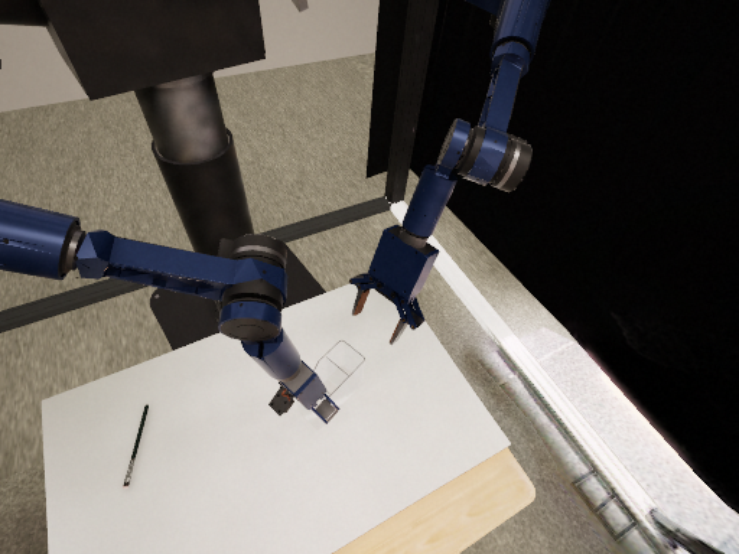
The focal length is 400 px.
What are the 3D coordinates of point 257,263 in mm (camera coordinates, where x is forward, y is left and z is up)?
(415, 117, 14)

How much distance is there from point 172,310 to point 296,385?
892 millimetres

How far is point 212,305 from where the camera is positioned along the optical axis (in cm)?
125.7

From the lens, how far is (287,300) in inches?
51.21

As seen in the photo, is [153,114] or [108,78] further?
[153,114]

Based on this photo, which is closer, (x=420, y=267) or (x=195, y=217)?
(x=420, y=267)

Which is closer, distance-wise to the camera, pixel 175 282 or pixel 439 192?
pixel 175 282

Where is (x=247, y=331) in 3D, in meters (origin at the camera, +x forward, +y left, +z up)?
(0.411, 0.126, -0.056)

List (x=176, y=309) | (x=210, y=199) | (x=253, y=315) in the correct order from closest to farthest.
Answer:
1. (x=253, y=315)
2. (x=210, y=199)
3. (x=176, y=309)

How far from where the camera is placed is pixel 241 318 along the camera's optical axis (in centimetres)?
38.5

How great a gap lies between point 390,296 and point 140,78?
1.665 feet

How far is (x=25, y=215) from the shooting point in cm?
33.0

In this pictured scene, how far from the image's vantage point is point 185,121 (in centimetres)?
71.2

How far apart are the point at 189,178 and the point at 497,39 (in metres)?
0.601

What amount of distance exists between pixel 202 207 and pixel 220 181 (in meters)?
0.073

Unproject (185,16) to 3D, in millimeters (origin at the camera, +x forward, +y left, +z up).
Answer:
(588, 272, 386)

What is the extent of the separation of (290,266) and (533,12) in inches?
40.83

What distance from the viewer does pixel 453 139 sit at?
481 millimetres

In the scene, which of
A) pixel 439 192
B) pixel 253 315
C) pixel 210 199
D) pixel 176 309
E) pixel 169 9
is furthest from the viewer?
pixel 176 309

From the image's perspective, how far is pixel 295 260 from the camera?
4.622ft

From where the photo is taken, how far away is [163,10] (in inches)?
22.33

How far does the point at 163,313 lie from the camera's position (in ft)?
4.065

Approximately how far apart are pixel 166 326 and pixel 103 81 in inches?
31.65
